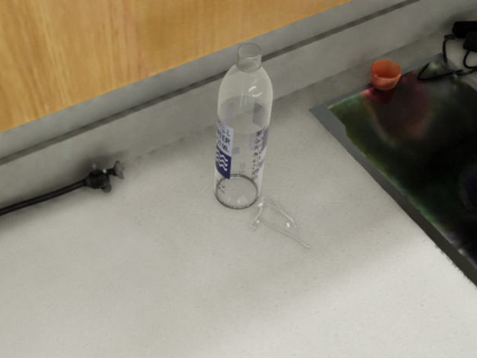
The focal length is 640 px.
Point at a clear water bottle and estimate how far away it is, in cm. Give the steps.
Pixel: (251, 125)
Edge pixels: (216, 131), (267, 137)
Size in the image = sqrt((267 - 216)^2 + (137 - 131)^2) = 51 px
Actual size: about 7.2 cm
Depth = focal length * actual size / size in the image = 640 * 7.2 / 51 = 90.4 cm
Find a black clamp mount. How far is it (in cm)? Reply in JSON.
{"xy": [98, 177], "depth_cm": 100.8}
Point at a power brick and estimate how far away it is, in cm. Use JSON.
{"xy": [474, 34], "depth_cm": 121.6}
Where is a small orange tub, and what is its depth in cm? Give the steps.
Pixel: (383, 70)
Edge pixels: (370, 75), (400, 75)
Size in the image = 400 - 370 = 30 px
Actual size: about 5.1 cm
Depth = focal length * actual size / size in the image = 640 * 5.1 / 30 = 108.8 cm
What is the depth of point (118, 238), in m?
0.978
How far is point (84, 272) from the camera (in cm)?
94.1
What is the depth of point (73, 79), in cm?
43.5
